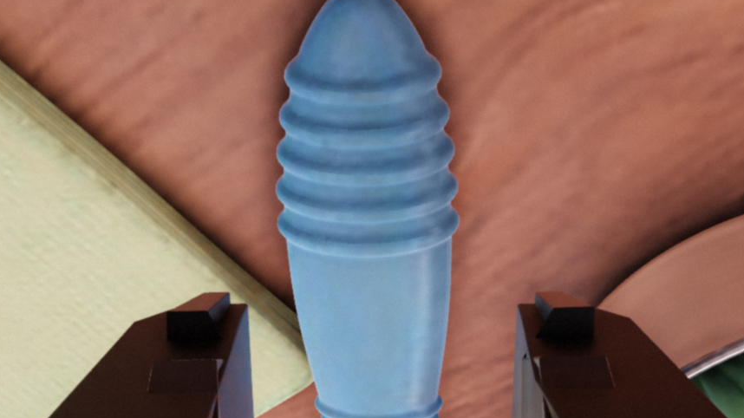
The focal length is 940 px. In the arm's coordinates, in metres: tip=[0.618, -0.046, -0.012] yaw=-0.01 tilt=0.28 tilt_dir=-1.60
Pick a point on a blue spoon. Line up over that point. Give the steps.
Blue spoon: pixel (355, 73)
Where the gripper would land: (386, 259)
Offset right in the picture ≈ -0.003 m
Offset up in the picture ≈ 0.025 m
Picture right, in the arm's axes = (cos(yaw), sin(yaw)) = (cos(-0.01), sin(-0.01)) = (1.000, -0.010)
Picture up, in the arm's axes = (-sin(yaw), cos(yaw)) = (0.010, 1.000)
Move = offset right × picture right + offset up × picture up = -0.003 × (1.000, -0.010) + 0.025 × (0.010, 1.000) = (-0.003, 0.025) m
Goal = tip + move = (0.618, -0.046) + (-0.003, 0.025) = (0.615, -0.021) m
Length of the move = √((-0.003)² + 0.025²) = 0.025 m
Lined up already (within 0.02 m)? 0.025 ≥ 0.02, so no
